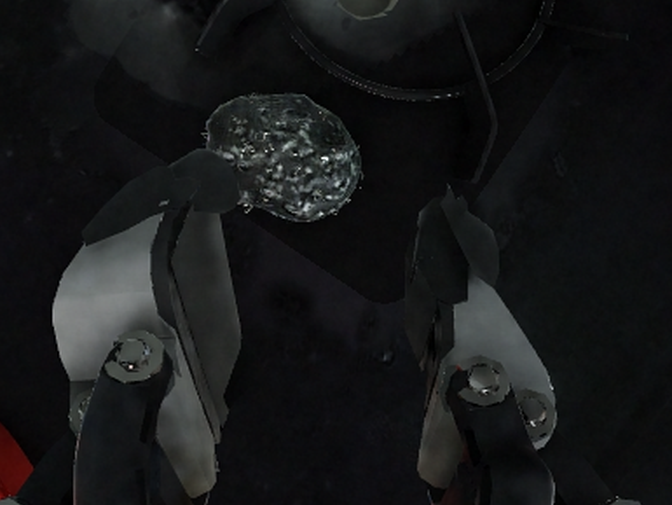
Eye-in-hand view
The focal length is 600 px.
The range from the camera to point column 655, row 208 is 22.5 centimeters.
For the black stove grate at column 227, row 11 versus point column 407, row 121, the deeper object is point column 407, row 121.
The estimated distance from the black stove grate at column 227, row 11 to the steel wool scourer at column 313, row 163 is 7.4 centimeters.
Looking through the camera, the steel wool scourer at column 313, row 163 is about 23.0 centimeters away.
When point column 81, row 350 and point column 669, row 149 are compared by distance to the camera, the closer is point column 81, row 350.
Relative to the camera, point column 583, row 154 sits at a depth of 26.6 centimeters.
